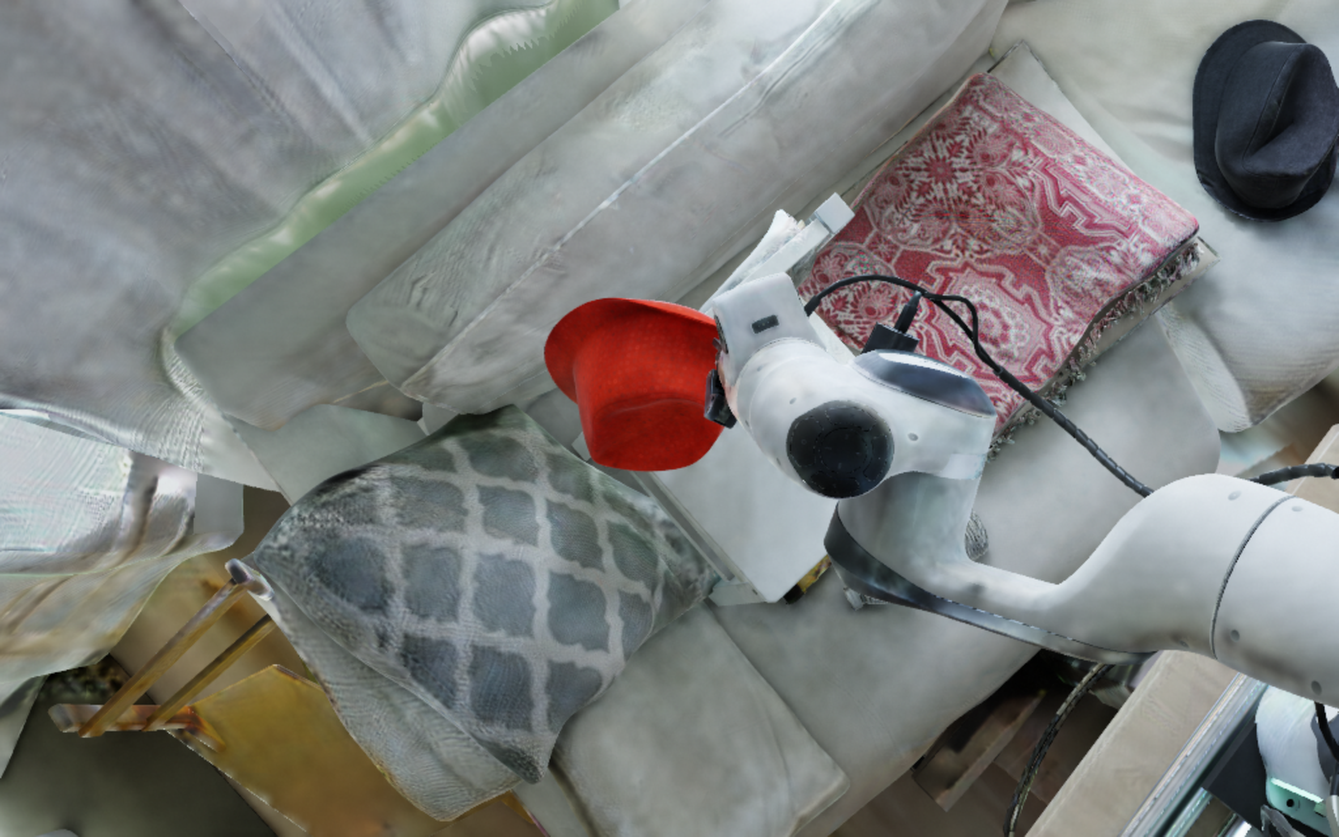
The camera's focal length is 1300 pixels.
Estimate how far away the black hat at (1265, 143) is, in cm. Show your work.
True size ~ 27.6 cm
Edges: (1265, 19), (1265, 222)
Size in the image = 222 - 19 = 203 px
Depth = focal length * true size / size in the image = 1300 * 27.6 / 203 = 176.7 cm
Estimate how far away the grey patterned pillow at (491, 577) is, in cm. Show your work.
True size ~ 43.3 cm
Edges: (336, 713), (608, 476)
Size in the image = sqrt((608 - 336)**2 + (713 - 476)**2) = 361 px
Depth = focal length * true size / size in the image = 1300 * 43.3 / 361 = 155.9 cm
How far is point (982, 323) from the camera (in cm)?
167.4
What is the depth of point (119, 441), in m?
1.46
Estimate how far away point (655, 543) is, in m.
1.62
